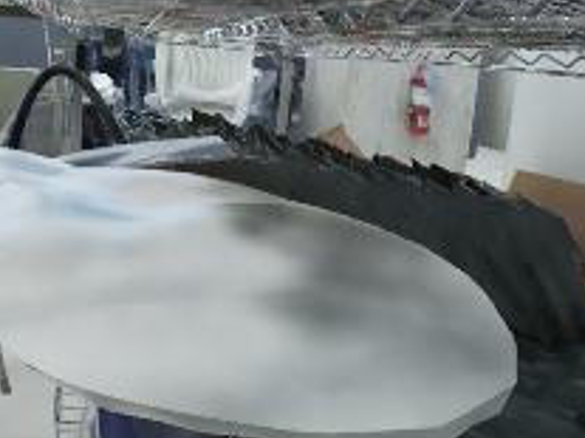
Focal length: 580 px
The distance from the camera to point column 162, row 343 is seven centimetres.
Between point column 162, row 343 and point column 165, row 187, the distance is eight centimetres.
From the viewpoint of this photo, the white oval disc near column 360, row 337 is eight centimetres away.
The camera is separated from point column 255, row 402 by seven centimetres.
The direct distance between the white oval disc near column 360, row 337 and point column 128, row 264 works out to four centimetres.
Going straight from point column 501, row 204 to point column 255, row 402 covers twenty-two centimetres.
From the lens, point column 196, row 382 is about seven centimetres away.
